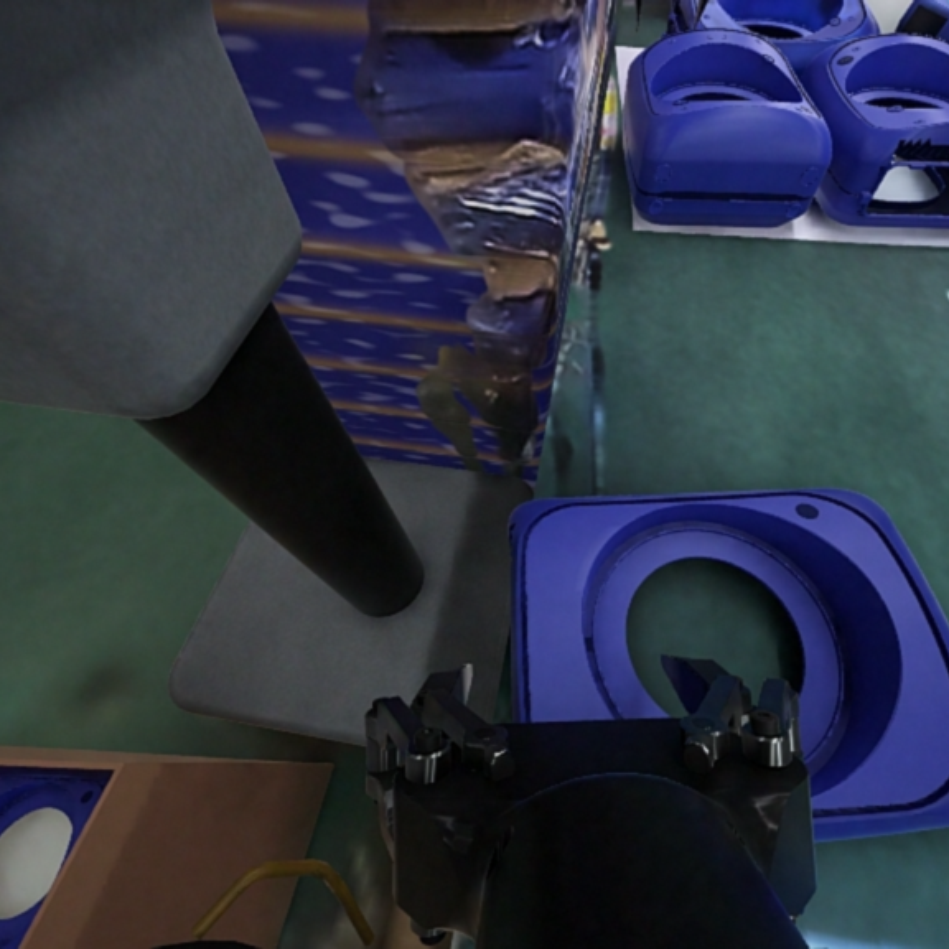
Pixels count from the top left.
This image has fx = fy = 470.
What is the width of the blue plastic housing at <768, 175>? 18.9 cm
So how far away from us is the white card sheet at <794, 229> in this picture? 46.1 cm
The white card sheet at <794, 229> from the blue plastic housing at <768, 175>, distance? 7.4 cm
